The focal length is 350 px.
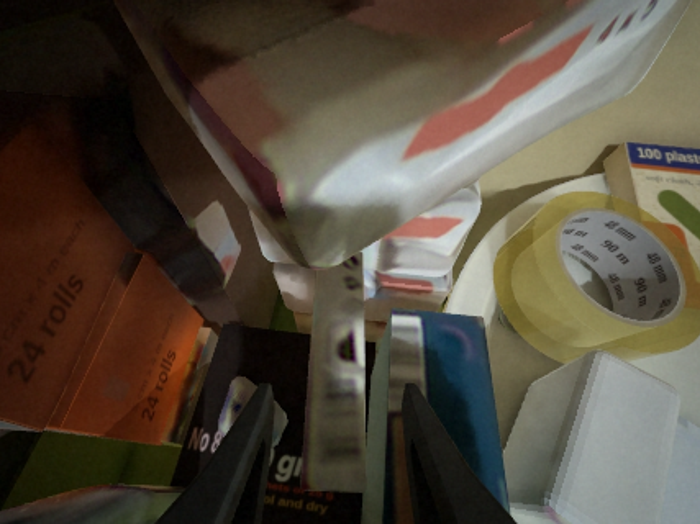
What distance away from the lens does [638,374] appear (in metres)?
0.158

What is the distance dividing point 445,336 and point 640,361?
0.187 metres

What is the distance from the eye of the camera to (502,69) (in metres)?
0.067

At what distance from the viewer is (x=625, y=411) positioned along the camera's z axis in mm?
149

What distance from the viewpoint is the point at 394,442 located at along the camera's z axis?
4.69 inches

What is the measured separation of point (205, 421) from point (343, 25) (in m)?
0.222

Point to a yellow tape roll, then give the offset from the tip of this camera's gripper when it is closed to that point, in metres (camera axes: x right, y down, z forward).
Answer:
(656, 295), offset (0.198, -0.021, 0.113)

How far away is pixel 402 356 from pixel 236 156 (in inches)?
4.14

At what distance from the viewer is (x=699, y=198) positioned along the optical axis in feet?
0.895

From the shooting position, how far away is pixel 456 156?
79 mm

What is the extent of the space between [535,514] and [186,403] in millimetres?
197

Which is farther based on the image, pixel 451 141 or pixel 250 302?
pixel 250 302

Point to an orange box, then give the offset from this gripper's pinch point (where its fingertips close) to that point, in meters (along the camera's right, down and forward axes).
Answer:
(107, 390), offset (-0.108, 0.017, 0.044)

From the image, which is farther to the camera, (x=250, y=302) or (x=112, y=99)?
(x=250, y=302)

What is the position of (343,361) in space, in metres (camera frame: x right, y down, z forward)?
(-0.002, 0.034, 0.117)

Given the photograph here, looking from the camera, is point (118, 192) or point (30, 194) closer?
point (30, 194)

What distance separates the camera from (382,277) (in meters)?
0.183

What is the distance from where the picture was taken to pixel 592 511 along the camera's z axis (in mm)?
130

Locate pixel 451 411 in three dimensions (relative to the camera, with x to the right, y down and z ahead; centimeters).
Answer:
(3.6, 5.4, 12.6)
